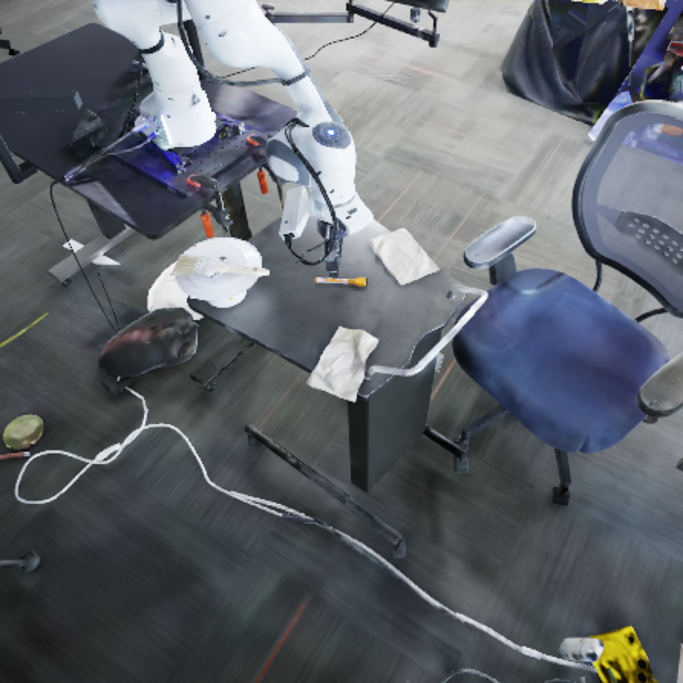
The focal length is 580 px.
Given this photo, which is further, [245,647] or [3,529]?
[3,529]

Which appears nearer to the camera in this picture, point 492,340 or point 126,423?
point 492,340

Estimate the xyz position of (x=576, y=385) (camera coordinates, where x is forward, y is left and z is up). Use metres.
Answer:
(1.442, -0.585, -0.108)

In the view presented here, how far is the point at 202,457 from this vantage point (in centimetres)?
186.5

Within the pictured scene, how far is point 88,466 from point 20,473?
0.675 feet

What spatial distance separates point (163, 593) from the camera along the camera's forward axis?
162.3cm

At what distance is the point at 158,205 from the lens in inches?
55.98

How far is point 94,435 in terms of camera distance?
192.3 cm

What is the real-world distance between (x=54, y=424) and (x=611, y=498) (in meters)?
1.778

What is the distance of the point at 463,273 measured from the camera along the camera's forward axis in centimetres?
231.3

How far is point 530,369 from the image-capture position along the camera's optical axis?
58.18 inches

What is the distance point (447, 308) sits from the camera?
1.295 m

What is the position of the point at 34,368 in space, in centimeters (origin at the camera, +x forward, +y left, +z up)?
(209.3, 108.5, -9.4)

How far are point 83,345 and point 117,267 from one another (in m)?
0.395

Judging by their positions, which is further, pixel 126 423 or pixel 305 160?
pixel 126 423

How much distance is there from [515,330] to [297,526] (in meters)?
0.839

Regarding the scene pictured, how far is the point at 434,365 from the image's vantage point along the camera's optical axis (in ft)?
4.939
